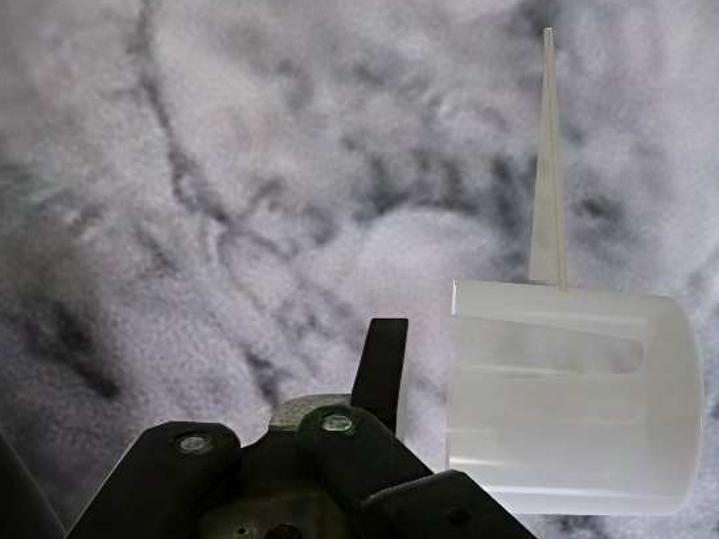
depth of point (x=201, y=523): 10.8 centimeters.
viewer distance to point (x=368, y=455): 10.6 centimeters.
how much farther point (x=438, y=445) is than point (x=210, y=11): 3.1 centimeters.
point (x=344, y=209) distance from viewpoint: 18.9 centimeters.
point (x=373, y=505) distance to camera: 9.3 centimeters.
estimated depth of point (x=302, y=530): 11.2 centimeters.
